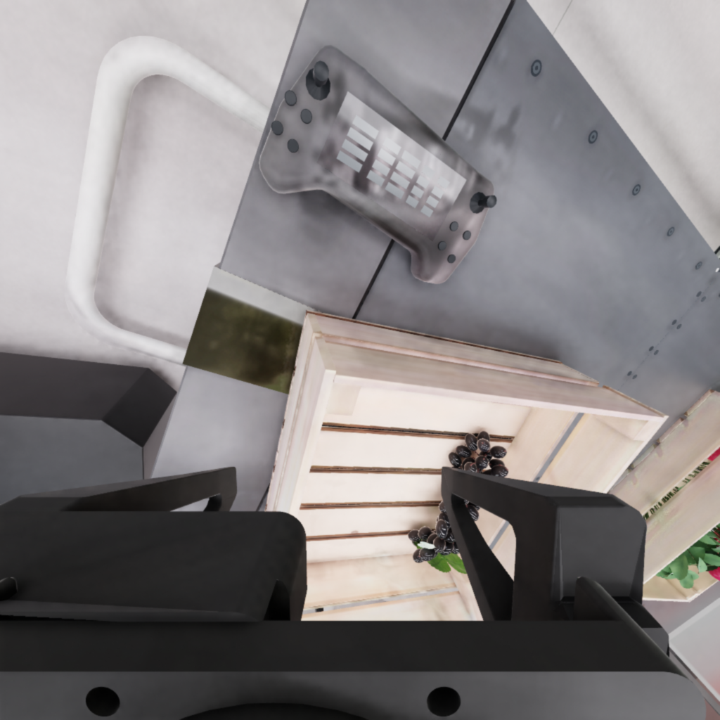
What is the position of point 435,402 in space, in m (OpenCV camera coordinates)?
(0.104, 0.059, 0.388)

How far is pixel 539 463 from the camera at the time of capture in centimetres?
41.8

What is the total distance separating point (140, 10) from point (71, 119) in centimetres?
22.3

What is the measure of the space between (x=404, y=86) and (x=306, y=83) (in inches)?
3.67

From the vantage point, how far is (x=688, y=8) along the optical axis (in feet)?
2.243

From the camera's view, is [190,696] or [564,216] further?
[564,216]

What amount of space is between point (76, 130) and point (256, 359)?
0.631m

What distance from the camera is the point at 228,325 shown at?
0.936ft

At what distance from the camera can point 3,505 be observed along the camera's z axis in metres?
0.062

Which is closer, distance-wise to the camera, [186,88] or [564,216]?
[564,216]

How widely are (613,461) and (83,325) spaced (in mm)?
940

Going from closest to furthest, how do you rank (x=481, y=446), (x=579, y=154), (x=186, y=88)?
(x=579, y=154), (x=481, y=446), (x=186, y=88)

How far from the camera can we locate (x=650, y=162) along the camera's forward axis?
832mm

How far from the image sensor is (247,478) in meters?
0.376

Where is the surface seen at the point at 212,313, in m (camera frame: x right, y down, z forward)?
(-0.145, -0.045, 0.277)

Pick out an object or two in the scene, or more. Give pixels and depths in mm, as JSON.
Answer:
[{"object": "gray handheld remote controller", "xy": [440, 212], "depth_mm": 257}]

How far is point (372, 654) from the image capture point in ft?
0.113

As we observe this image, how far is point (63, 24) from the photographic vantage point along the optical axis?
46.8cm
